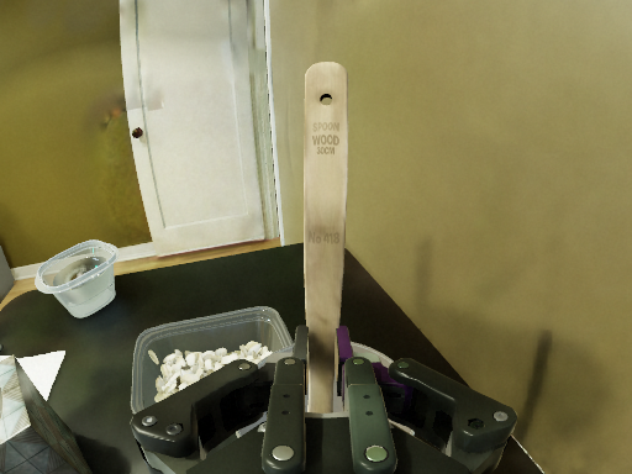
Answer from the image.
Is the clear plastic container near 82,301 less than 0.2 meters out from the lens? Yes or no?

No

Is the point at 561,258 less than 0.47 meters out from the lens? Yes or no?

Yes

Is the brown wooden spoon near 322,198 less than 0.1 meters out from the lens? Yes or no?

No

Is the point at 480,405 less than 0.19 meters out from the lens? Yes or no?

Yes

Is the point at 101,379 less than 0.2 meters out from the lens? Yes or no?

No

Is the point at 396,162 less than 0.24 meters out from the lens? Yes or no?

No

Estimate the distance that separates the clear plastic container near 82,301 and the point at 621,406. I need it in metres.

Approx. 0.706 meters

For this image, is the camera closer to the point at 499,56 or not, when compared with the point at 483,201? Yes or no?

Yes

